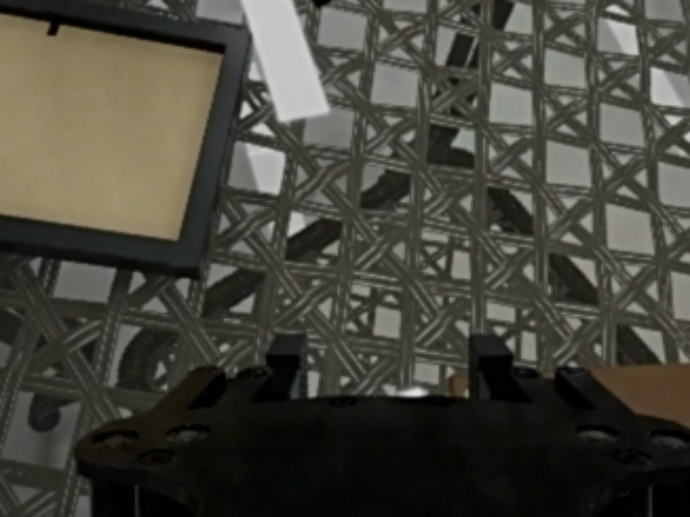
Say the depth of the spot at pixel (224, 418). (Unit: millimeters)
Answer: 111 mm
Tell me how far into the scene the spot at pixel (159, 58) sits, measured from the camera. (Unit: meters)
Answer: 0.295 m
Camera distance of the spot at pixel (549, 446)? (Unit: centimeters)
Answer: 9.9 cm
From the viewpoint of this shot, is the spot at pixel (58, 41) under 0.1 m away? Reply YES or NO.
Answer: NO
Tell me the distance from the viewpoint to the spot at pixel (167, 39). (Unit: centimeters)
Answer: 29.5 cm
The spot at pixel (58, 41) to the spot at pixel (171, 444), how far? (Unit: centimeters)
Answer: 24.3 cm
